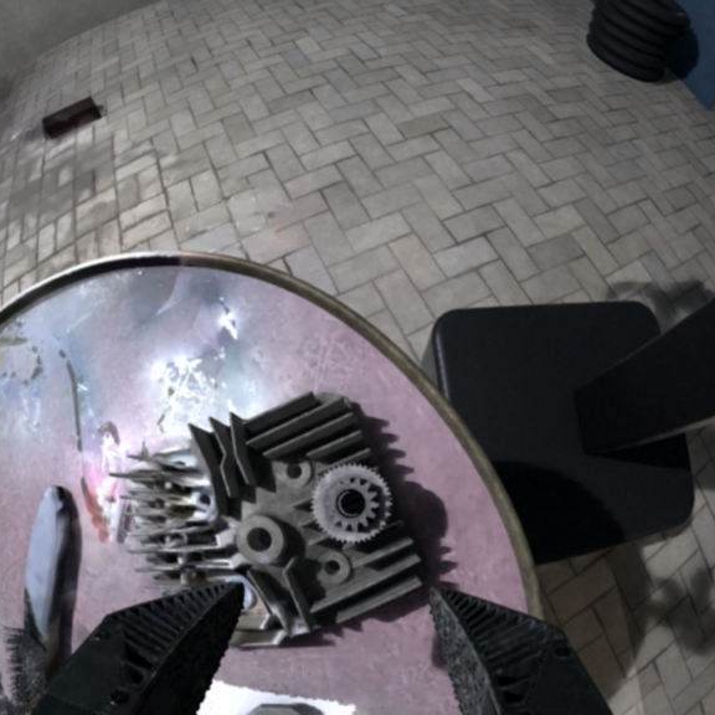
gripper-frame in-plane gripper move to the brush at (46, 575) (inches): 8.2 to the left / 2.6 down
Tool tip up/down in camera frame to the spot at (298, 447): up
side shift to align with the grey metal gear (inches): 0.5 to the right
